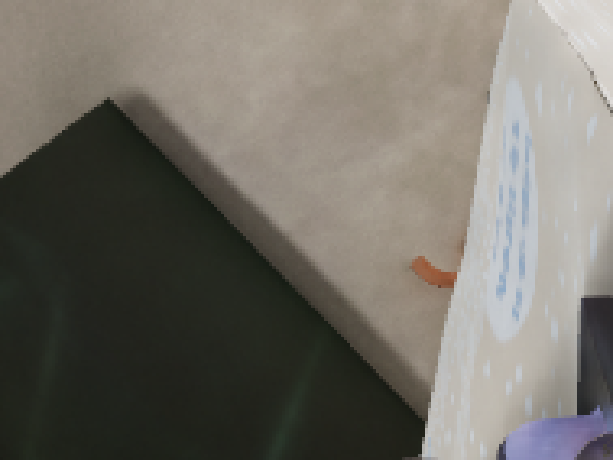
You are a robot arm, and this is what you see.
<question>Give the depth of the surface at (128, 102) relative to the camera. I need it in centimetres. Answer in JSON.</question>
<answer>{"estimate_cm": 164}</answer>
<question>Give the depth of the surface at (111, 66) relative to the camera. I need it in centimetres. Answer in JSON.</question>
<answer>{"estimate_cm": 163}</answer>
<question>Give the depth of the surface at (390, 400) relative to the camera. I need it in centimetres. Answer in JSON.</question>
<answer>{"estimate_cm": 167}</answer>
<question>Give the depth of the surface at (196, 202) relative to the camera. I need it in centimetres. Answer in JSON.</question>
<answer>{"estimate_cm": 163}</answer>
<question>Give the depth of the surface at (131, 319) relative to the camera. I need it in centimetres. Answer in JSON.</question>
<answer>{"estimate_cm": 135}</answer>
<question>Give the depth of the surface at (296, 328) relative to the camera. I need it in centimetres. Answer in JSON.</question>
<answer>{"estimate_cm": 161}</answer>
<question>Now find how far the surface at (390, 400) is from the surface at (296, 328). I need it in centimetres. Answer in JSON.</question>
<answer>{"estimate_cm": 16}</answer>
